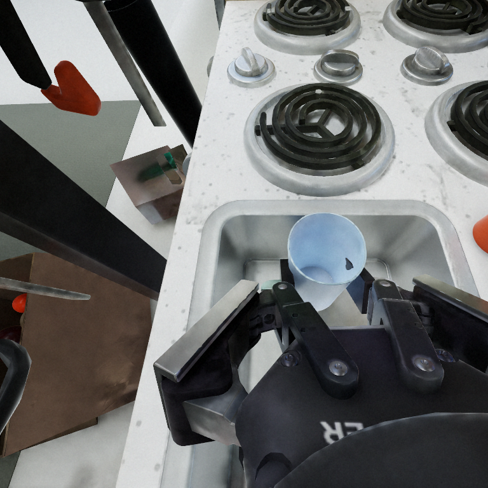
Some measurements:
How long is a straight line from the fingertips to the stove knob at 250,65, in mm?
221
